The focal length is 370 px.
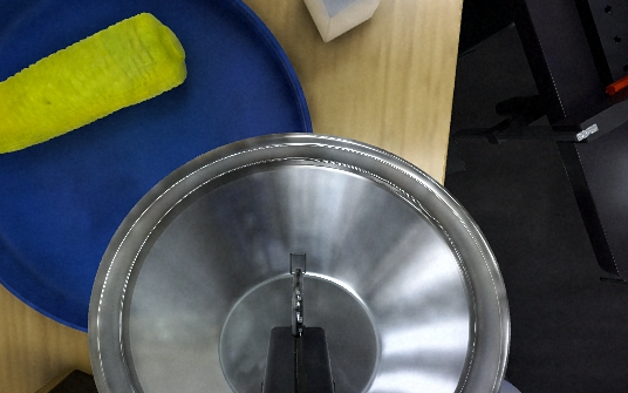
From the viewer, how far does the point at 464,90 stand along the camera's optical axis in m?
1.036

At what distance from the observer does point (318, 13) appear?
8.12 inches

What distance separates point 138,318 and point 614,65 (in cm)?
39.2

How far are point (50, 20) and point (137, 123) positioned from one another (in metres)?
0.085

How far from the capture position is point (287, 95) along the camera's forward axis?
236mm

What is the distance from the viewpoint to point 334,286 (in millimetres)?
102

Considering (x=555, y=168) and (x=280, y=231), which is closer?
(x=280, y=231)

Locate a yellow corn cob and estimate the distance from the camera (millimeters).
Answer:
(121, 80), 197 millimeters

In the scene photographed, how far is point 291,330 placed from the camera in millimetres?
94

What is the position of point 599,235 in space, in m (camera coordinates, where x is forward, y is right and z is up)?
(0.358, 0.269, -0.036)

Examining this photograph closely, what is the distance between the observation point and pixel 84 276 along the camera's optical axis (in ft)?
0.844

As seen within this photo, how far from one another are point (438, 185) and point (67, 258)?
26.6 centimetres

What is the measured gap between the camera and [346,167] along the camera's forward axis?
104 millimetres

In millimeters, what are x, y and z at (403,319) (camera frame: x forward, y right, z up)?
(106, 25, -35)

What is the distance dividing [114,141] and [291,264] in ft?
0.654

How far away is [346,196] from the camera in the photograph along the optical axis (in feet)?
0.339

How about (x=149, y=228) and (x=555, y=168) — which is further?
(x=555, y=168)

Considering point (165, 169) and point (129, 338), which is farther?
point (165, 169)
